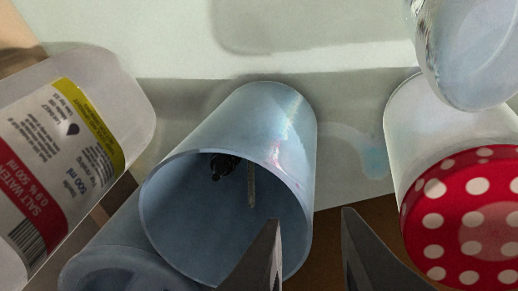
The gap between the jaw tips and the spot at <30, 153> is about 15 cm.
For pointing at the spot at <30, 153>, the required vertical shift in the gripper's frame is down.
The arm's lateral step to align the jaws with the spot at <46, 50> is 19 cm to the left.
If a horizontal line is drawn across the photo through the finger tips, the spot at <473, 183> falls above it.
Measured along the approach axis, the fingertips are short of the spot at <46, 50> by 19 cm.
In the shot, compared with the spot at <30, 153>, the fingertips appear lower.
